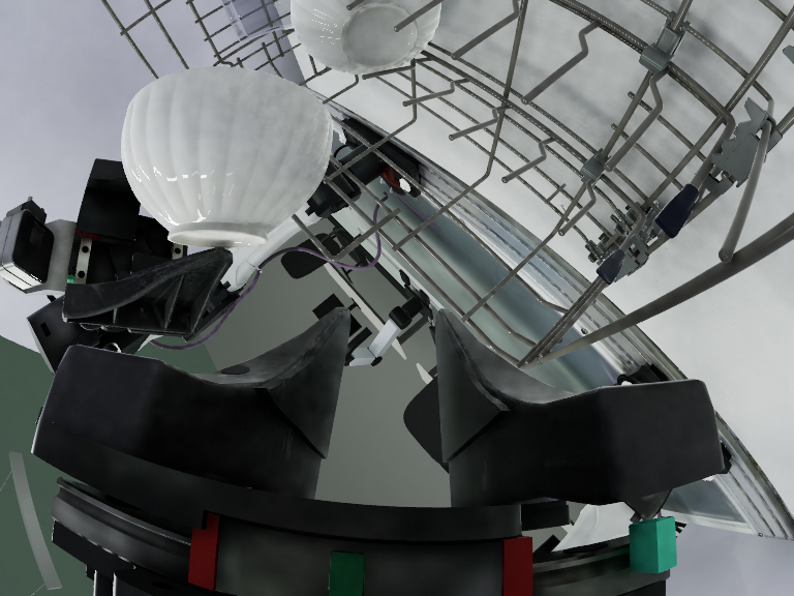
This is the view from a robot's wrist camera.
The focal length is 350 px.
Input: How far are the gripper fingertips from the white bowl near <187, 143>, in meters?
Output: Distance is 0.107 meters.
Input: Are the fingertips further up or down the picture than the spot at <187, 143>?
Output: In the picture, the fingertips appear further down.
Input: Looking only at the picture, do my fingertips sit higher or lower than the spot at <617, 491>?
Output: The fingertips are higher in the picture.
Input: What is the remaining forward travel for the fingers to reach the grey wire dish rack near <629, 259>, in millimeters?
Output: 52 millimeters more.
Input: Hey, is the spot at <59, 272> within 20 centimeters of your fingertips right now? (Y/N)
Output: N
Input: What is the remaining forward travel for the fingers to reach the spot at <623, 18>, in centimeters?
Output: The spot at <623, 18>: 14.3 centimeters.
